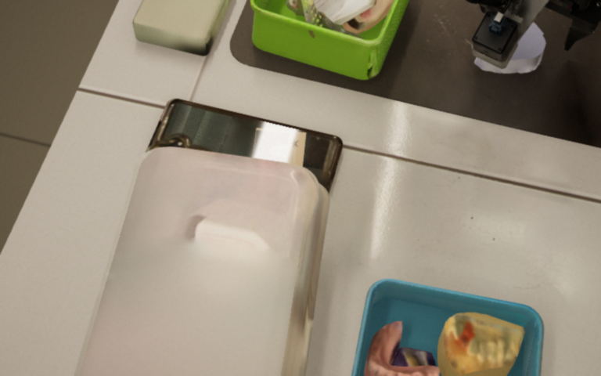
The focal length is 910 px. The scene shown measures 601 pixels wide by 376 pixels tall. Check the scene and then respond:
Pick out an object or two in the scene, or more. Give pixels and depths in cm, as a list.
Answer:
- green plastic basket [273,27]: 88.5 cm

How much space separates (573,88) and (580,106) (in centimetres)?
2.3

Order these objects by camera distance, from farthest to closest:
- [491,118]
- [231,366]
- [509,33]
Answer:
1. [491,118]
2. [509,33]
3. [231,366]

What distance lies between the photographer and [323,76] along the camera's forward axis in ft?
2.99

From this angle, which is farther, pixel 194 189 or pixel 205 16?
pixel 205 16

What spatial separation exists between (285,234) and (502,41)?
0.820ft

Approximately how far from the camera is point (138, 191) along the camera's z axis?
69.7cm

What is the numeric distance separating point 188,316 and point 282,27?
34.9cm

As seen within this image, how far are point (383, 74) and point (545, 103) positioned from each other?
0.531ft

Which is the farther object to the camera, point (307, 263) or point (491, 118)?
point (491, 118)

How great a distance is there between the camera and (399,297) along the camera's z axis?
765 millimetres

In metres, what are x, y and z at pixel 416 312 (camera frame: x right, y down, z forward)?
(0.099, 0.106, 0.776)

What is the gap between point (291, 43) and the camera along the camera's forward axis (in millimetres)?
893

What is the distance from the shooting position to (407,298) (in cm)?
76.1

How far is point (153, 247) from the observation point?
66.8 centimetres

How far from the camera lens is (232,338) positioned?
0.63 meters

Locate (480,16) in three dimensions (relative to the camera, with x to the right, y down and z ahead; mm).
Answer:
(190, -181, 958)

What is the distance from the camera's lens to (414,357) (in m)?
0.74
